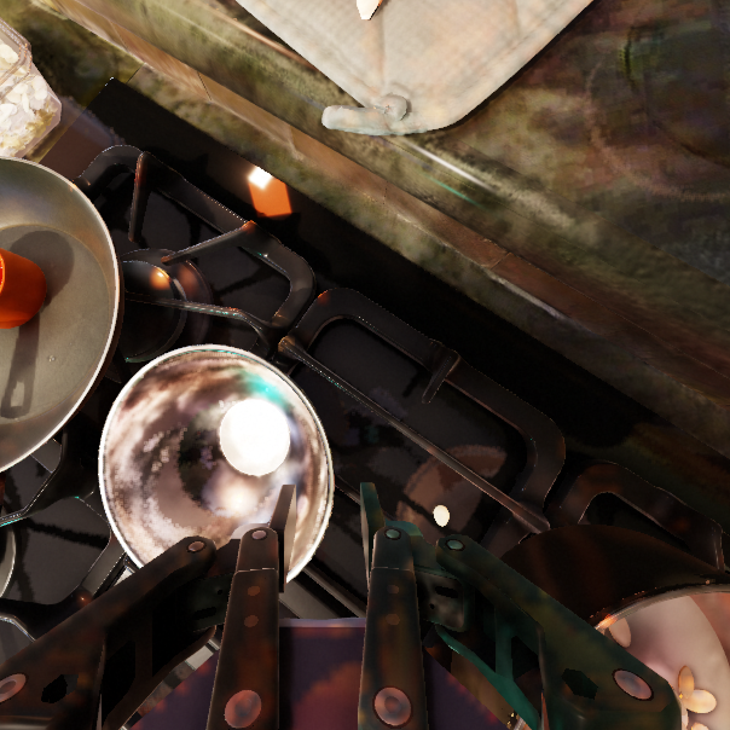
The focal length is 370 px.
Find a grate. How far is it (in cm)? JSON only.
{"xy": [529, 519], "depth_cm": 22.0}
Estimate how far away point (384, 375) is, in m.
0.295
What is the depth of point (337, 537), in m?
0.275
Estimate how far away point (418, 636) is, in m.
0.078
